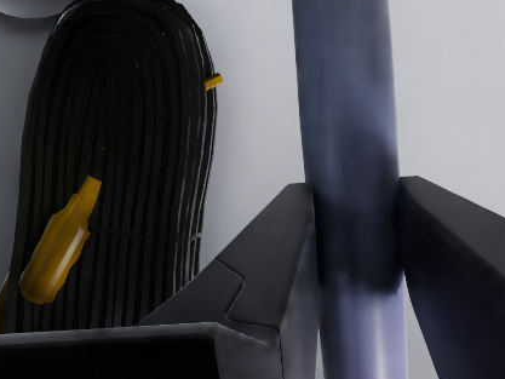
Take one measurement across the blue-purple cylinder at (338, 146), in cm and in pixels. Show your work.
Real span: about 1.6 cm
Edge pixels: (302, 149), (398, 142)
Span in the image = sqrt((398 - 302)^2 + (149 - 142)^2) = 96 px
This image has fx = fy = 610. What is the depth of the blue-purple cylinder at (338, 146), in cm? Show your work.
Depth = focal length * real span / span in the image = 610 * 1.6 / 96 = 10.2 cm
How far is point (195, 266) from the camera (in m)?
0.160
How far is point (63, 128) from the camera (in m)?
0.144
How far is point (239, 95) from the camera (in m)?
0.176
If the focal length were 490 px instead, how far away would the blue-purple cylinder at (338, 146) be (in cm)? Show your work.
Depth = focal length * real span / span in the image = 490 * 1.6 / 96 = 8.2 cm
